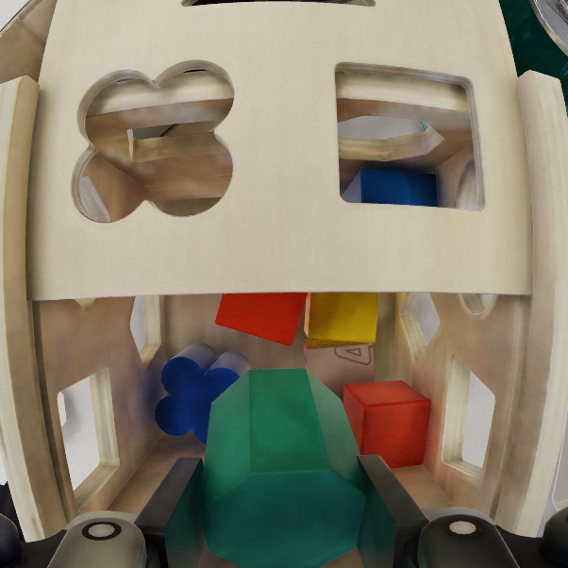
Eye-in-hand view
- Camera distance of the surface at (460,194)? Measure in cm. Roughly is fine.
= 13
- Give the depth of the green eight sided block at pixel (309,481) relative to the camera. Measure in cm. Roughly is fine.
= 7
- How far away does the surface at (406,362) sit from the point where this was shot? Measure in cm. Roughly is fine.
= 18
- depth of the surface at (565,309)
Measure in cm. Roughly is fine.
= 7
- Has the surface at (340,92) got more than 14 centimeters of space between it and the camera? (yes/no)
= no
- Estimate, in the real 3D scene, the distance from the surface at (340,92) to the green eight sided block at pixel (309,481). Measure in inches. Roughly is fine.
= 3
